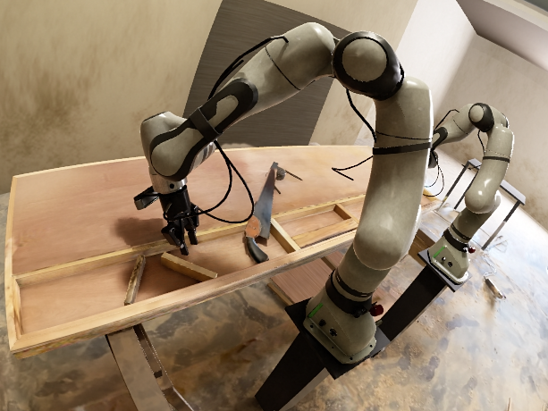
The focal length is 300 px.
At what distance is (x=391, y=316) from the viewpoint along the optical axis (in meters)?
1.361

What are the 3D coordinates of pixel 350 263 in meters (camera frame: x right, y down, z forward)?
(0.168, 0.127, 0.632)

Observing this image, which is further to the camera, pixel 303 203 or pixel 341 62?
pixel 303 203

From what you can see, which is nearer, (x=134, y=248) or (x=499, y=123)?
(x=134, y=248)

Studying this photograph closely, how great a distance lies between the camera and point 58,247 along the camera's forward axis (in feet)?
2.202

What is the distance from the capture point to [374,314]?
2.161ft

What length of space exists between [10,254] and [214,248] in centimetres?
62.7

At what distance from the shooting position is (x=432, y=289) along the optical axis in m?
1.161

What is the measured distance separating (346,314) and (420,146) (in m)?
0.419

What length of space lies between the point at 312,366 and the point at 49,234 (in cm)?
85.4

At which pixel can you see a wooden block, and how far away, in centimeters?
[185,269], 78.2 centimeters

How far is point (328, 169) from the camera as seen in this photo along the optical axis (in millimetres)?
1518

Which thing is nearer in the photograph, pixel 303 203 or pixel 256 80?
pixel 256 80

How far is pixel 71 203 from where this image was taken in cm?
81.2

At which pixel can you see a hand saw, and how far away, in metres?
[263,203], 1.074 metres

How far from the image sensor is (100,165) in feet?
3.301

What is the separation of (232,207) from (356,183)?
72.7 cm

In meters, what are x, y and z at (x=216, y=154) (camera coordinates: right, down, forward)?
(-0.257, -0.229, 1.312)

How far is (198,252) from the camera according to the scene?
34.56 inches
